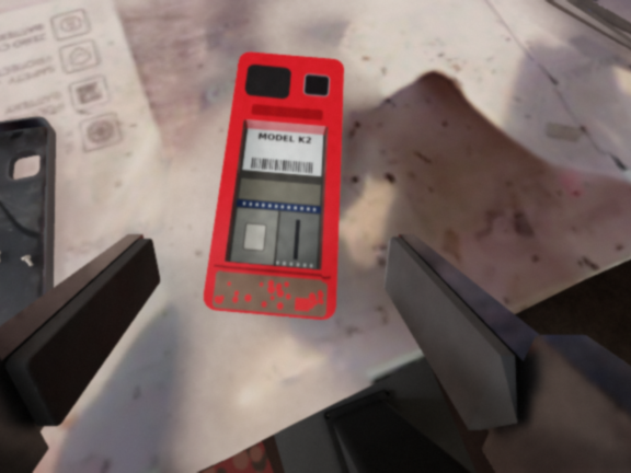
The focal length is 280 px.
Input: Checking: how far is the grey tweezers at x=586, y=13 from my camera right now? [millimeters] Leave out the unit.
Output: 167
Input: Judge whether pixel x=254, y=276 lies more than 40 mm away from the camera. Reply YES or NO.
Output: YES
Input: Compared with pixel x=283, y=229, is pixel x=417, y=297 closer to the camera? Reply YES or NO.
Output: YES
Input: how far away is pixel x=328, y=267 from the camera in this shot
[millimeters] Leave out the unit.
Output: 104
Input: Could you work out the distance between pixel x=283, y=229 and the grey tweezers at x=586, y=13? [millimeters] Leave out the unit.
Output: 197
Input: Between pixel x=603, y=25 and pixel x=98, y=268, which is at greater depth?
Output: pixel x=603, y=25
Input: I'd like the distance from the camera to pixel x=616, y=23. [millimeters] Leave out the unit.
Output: 170
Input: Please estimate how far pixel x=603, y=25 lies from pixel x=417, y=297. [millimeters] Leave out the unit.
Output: 201
